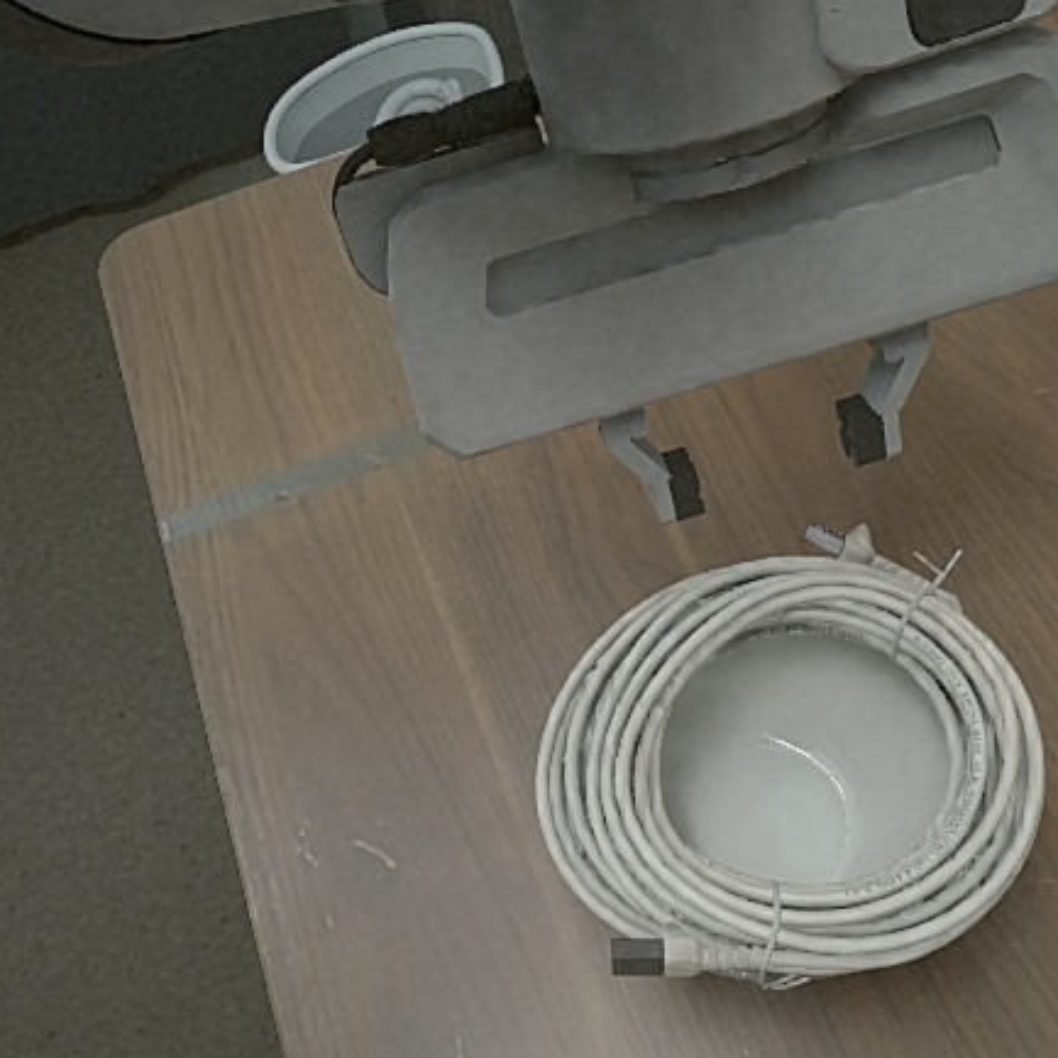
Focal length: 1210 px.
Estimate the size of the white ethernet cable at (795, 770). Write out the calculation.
Physical span ≈ 16.0 cm
Opposite edges: (559, 872), (1018, 675)
Apparent span = √((1018 - 559)² + (872 - 675)²) = 499 px
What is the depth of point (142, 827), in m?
1.45
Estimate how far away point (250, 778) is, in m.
0.50
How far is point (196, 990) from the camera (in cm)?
134.8
